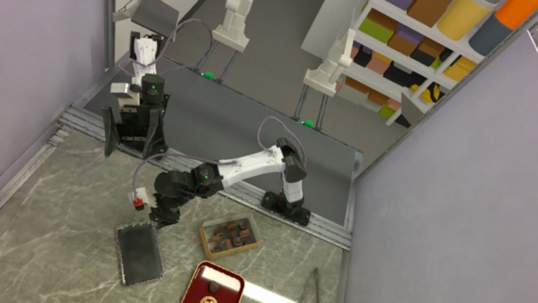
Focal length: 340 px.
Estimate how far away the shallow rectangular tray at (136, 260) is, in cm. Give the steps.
True span: about 19.6 cm
Edge pixels: (133, 222), (144, 282)
Span in the image = sqrt((144 - 133)^2 + (282 - 222)^2) = 61 px
Depth = focal length * true span / span in the image = 340 * 19.6 / 61 = 109.2 cm
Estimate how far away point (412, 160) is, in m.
1.181
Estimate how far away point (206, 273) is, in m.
1.106
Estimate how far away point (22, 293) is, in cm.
91.4
